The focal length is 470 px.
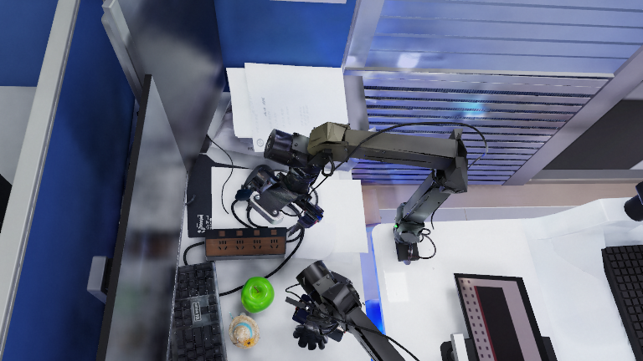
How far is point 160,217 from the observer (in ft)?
2.81

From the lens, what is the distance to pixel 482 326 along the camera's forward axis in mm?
1090

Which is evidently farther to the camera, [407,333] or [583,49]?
[583,49]

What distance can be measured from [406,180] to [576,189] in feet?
2.84

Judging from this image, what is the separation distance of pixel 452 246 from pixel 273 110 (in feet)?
1.95

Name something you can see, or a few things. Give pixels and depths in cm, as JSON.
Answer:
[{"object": "computer monitor", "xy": [152, 282], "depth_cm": 80.8}, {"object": "green apple", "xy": [255, 287], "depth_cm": 106.6}, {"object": "small figurine", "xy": [240, 329], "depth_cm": 103.1}]

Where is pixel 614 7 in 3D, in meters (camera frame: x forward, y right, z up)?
(1.270, 0.789, 0.469)

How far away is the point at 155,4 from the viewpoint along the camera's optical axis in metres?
0.80

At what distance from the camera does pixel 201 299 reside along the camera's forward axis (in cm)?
108.2

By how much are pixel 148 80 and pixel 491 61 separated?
105.9 cm

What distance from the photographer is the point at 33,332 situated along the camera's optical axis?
71.7 centimetres

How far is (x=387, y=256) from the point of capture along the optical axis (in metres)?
1.22

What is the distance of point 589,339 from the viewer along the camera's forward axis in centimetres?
116.0

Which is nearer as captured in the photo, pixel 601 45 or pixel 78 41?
pixel 78 41

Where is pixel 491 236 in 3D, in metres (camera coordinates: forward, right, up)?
(1.271, 0.457, -0.150)

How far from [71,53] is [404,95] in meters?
1.00

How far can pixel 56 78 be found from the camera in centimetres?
81.5

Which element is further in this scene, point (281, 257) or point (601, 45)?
point (601, 45)
